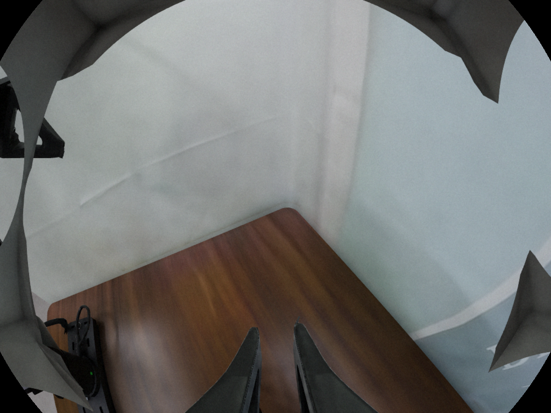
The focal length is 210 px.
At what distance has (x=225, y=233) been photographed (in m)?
0.36

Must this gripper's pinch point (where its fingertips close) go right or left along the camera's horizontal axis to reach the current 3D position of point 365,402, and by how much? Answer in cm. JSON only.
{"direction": "right", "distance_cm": 2.3}

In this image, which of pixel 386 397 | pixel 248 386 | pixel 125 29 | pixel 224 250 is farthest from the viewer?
pixel 224 250

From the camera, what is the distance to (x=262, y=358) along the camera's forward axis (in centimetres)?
22.0

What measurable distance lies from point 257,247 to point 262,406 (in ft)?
0.79

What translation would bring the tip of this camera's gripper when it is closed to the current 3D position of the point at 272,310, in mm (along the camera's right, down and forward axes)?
(-5, 81, 178)

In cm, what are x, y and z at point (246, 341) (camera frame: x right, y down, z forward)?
(-1.2, 5.4, 7.4)

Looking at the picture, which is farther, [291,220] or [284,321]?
[291,220]

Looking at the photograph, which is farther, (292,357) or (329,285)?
(329,285)

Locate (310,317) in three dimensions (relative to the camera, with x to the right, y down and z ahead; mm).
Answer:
(46, 148, 258)

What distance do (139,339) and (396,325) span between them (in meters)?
0.37

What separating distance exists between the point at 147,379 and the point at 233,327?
15.1 cm

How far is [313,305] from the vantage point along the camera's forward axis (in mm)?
270

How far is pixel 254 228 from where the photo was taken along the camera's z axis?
0.37 meters

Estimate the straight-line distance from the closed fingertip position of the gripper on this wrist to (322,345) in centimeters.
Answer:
19.2

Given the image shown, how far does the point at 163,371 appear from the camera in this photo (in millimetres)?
197

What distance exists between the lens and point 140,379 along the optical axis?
18.2 cm

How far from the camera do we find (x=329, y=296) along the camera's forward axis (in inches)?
10.94

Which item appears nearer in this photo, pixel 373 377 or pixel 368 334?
pixel 373 377

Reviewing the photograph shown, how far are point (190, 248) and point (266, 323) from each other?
0.18 m

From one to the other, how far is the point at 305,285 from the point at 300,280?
0.038 ft

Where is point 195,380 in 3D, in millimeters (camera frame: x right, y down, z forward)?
(-101, 219, 194)

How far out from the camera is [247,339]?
0.08 metres

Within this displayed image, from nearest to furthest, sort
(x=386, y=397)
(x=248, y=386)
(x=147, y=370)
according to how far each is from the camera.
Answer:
1. (x=248, y=386)
2. (x=386, y=397)
3. (x=147, y=370)

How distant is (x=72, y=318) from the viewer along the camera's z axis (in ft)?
0.73

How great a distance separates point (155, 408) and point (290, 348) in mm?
206

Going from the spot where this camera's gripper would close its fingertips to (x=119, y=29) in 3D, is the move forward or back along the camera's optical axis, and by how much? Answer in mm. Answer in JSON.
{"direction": "back", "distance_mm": 80}
